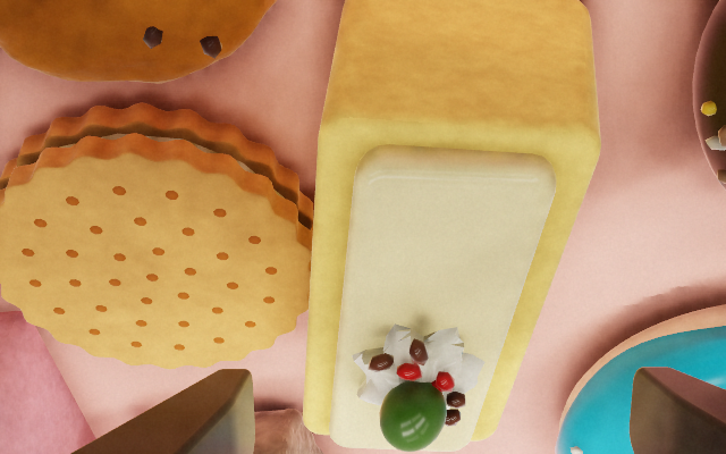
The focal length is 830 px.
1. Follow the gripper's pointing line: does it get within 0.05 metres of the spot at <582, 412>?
yes
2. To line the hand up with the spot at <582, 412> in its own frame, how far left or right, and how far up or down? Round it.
0.03 metres right, then 0.02 metres down
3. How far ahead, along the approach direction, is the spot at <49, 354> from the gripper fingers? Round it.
~0.05 metres
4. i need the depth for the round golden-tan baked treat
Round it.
~0.12 metres
